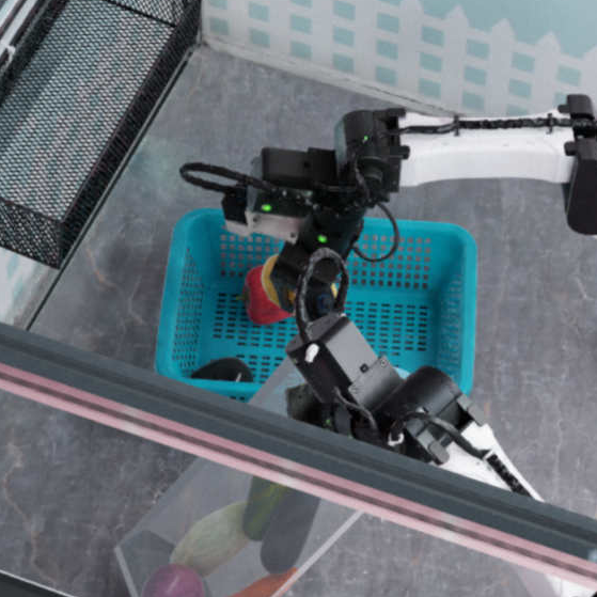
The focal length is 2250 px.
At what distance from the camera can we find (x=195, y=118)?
2.884 m

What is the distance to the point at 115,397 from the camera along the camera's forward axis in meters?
1.390

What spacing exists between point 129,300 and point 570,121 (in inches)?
25.63

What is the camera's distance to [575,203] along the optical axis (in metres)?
2.331

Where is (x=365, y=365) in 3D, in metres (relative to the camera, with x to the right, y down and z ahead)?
(0.059, 0.059, 1.967)

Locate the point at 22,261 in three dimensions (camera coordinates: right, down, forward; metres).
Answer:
(-0.333, -0.045, 2.717)

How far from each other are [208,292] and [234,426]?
1318 mm

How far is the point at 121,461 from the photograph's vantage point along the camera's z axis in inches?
100.73

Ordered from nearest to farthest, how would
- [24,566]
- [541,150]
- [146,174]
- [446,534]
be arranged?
[446,534] → [541,150] → [24,566] → [146,174]

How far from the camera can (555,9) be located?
2.736 meters

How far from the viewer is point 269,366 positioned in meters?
2.636

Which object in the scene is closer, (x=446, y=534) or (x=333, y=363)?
(x=446, y=534)

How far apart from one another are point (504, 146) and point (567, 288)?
1.516 feet

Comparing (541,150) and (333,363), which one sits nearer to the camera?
(333,363)

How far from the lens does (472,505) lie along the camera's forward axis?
4.445 feet

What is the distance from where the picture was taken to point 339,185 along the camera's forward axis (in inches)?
91.41

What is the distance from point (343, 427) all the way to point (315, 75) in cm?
101.0
